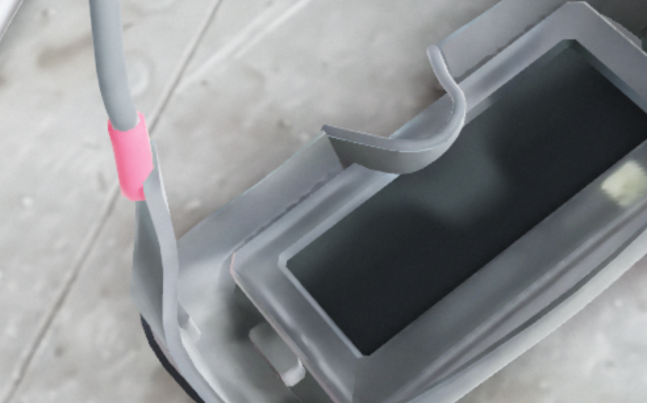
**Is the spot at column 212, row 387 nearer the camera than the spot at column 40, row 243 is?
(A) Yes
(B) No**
A

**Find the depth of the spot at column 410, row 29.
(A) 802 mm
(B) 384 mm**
B

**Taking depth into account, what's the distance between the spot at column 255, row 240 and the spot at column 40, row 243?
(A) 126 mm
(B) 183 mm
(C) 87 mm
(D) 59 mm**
D

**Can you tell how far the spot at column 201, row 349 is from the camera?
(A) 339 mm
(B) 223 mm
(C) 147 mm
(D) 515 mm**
A

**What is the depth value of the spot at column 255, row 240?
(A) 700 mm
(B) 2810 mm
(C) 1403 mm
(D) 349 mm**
D

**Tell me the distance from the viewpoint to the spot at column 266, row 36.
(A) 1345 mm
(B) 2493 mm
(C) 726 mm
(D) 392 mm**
D

